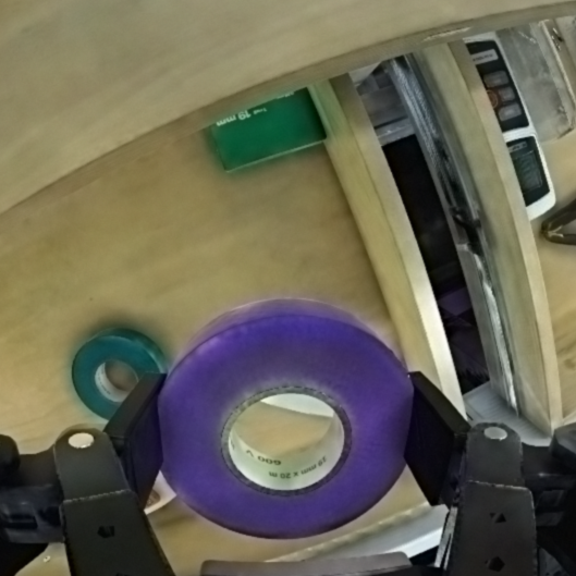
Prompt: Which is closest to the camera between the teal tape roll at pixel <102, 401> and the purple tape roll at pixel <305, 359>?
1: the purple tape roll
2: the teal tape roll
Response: 1

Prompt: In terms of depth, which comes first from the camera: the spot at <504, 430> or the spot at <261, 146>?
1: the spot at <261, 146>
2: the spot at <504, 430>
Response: 2

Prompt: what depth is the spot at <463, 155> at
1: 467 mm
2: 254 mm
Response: 2

